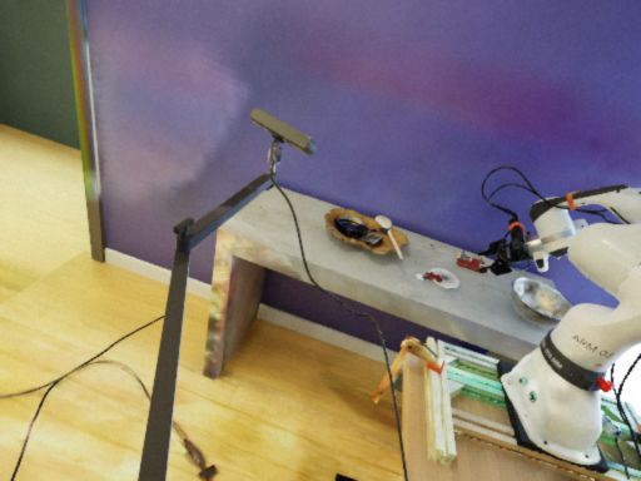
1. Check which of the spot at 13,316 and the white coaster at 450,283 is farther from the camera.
The spot at 13,316.
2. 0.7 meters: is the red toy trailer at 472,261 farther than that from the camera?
Yes.
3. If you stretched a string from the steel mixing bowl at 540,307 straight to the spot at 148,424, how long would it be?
Roughly 1.29 meters.
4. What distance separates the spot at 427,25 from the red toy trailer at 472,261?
Roughly 0.81 meters.
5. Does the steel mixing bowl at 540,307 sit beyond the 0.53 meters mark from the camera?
Yes.
